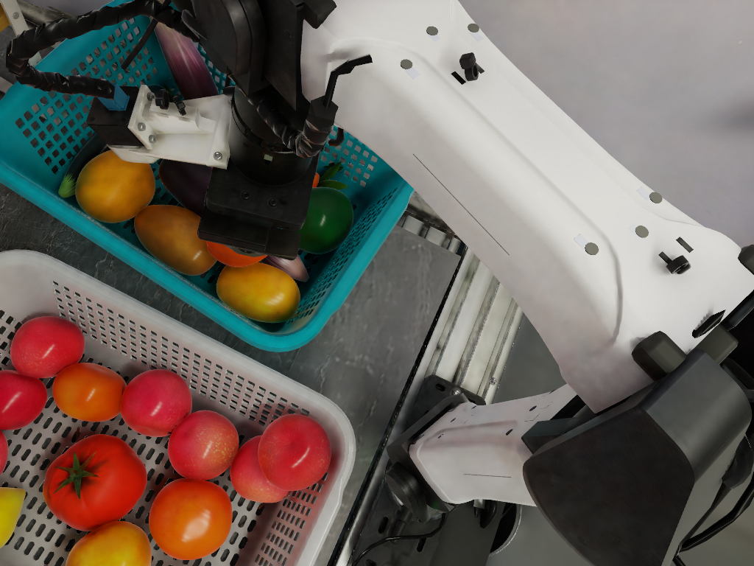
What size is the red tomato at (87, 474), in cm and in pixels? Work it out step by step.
True size: about 7.5 cm
Endpoints: (67, 449), (122, 517)
Size in the image = sqrt((122 - 67)^2 + (517 - 449)^2) = 87 px
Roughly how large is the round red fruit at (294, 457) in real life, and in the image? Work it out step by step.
True size: about 6.1 cm
Endpoints: (294, 414), (294, 490)
Size in the image = 490 - 414 = 76 px
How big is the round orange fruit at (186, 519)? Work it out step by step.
True size: about 6.8 cm
Endpoints: (148, 519), (231, 519)
Size in the image = 231 - 148 = 83 px
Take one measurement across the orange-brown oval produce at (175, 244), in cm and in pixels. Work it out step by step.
True size: about 7.6 cm
Endpoints: (160, 204), (187, 274)
Size in the image = sqrt((187 - 160)^2 + (274 - 204)^2) = 75 px
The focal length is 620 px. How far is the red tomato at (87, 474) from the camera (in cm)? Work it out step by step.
Distance from the camera = focal length * true size / size in the image = 620 * 7.5 / 87 = 53.4 cm
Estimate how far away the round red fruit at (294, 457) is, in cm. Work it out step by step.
Distance from the camera = focal length * true size / size in the image = 620 * 6.1 / 76 = 49.8 cm
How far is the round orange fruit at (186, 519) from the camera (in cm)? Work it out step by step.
Distance from the camera = focal length * true size / size in the image = 620 * 6.8 / 83 = 50.8 cm
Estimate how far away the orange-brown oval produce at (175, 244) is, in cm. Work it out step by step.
Distance from the camera = focal length * true size / size in the image = 620 * 7.6 / 75 = 62.8 cm
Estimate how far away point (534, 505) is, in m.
0.345
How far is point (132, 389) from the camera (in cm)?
54.0
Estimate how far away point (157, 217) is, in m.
0.600
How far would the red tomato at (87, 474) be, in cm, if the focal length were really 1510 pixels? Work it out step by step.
Distance from the camera = focal length * true size / size in the image = 1510 * 7.5 / 87 = 130.2 cm
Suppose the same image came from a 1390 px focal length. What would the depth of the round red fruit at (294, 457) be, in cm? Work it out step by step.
Distance from the camera = focal length * true size / size in the image = 1390 * 6.1 / 76 = 111.6 cm
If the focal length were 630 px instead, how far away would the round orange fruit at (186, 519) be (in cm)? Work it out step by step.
Distance from the camera = focal length * true size / size in the image = 630 * 6.8 / 83 = 51.6 cm
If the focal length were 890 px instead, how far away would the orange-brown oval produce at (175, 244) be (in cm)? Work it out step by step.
Distance from the camera = focal length * true size / size in the image = 890 * 7.6 / 75 = 90.2 cm
